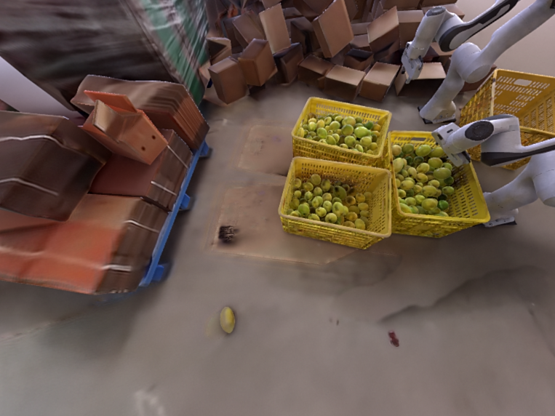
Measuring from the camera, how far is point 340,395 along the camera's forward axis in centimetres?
77.0

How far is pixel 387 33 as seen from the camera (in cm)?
129.1

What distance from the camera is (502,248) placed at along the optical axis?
0.950m

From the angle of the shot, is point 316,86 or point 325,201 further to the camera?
point 316,86

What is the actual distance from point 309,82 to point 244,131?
742 millimetres

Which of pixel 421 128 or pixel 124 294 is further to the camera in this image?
pixel 421 128

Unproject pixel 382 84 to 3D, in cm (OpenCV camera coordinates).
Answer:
(76.6, -90.8, 135.7)

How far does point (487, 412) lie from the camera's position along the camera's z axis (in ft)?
2.349

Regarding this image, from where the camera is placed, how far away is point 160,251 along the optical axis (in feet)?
3.284

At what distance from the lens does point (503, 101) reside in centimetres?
122.1

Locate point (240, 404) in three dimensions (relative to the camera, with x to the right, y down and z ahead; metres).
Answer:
(-0.158, 0.829, 0.784)

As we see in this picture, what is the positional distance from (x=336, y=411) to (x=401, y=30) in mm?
2425

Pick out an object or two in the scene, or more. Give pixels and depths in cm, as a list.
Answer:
- cardboard box [346,78]: 140.7 cm
- blue pallet [157,270]: 99.8 cm
- yellow plastic crate [346,239]: 94.2 cm

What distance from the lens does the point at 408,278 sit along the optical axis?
3.044 ft

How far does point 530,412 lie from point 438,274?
0.521m

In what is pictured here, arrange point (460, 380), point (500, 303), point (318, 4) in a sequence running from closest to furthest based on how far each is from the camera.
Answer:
point (460, 380)
point (500, 303)
point (318, 4)

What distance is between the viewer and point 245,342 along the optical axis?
2.863ft

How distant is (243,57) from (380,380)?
1.996 m
